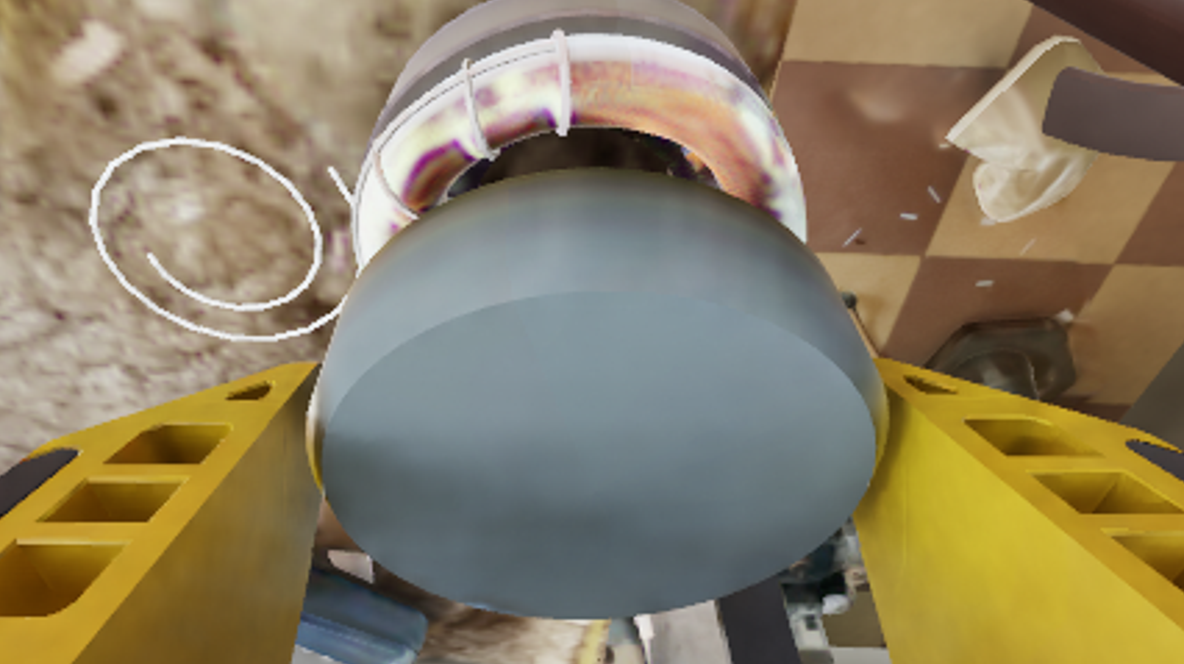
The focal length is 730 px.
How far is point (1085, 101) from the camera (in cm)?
37.8
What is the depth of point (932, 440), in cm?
9.0
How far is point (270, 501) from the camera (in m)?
0.093
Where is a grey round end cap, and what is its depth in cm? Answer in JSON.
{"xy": [632, 343], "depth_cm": 8.2}
